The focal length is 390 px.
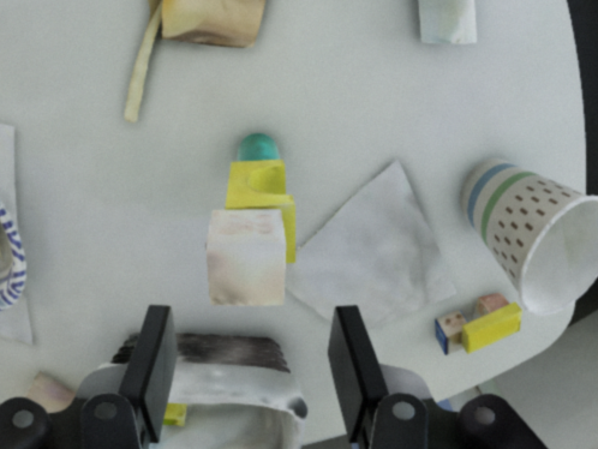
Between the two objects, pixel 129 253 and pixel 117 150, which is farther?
pixel 129 253

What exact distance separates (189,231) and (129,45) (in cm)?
14.7

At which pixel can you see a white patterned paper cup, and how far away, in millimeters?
[556, 233], 268 millimeters

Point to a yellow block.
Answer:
(264, 179)

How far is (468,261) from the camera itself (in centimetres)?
34.6

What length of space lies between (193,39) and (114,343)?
293mm

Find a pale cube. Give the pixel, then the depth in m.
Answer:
(250, 264), 0.140 m

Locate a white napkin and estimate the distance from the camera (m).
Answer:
(345, 268), 0.327 m

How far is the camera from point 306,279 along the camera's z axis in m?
0.329

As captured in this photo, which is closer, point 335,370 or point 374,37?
point 335,370

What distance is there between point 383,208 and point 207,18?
0.191m

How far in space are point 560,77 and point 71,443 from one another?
38.7 centimetres

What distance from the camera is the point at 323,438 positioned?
457 mm

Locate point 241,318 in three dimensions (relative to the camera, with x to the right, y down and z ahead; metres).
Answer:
(-0.050, 0.085, 0.344)

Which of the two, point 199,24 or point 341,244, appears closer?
point 199,24

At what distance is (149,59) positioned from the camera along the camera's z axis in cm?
23.4

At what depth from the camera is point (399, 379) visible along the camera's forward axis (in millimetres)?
94

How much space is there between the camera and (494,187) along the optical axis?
264mm

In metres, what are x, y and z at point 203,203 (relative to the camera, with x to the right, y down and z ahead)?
(-0.072, -0.015, 0.288)

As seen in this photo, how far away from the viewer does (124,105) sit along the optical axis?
0.806 ft

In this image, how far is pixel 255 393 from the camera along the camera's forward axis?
27.6cm
